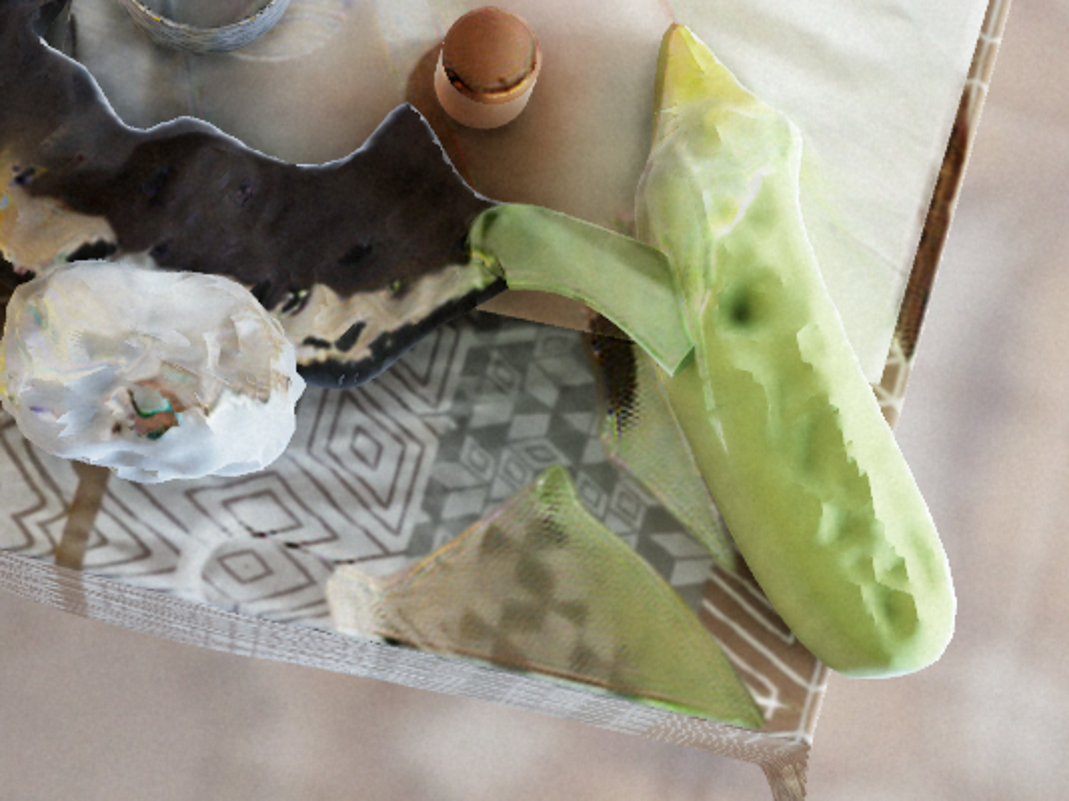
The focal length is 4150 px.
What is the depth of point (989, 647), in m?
2.687
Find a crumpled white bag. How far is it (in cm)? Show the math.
Pixel: (121, 341)
Edge pixels: (137, 482), (164, 272)
Size in pixels = √((164 − 137)² + (482 − 272)²) = 212 px
Actual size ≈ 9.4 cm
Distance from the camera = focal length × actual size ÷ size in pixels = 4150 × 9.4 ÷ 212 = 184.0 cm
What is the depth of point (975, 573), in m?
2.694
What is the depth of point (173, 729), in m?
2.622
